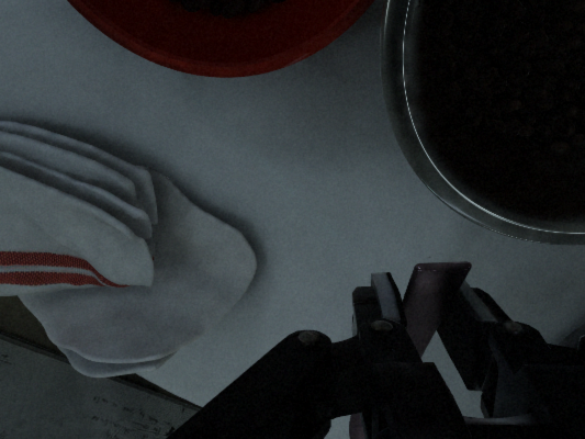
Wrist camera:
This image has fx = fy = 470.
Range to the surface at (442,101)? 23.9 cm
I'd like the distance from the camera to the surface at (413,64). 20.5 cm
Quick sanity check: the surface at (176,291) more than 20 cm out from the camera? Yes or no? Yes
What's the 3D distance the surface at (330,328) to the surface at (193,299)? 11.3 cm
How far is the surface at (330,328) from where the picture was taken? 37.4 cm
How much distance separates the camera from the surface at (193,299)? 33.1 cm
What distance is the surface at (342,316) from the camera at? 36.6 cm
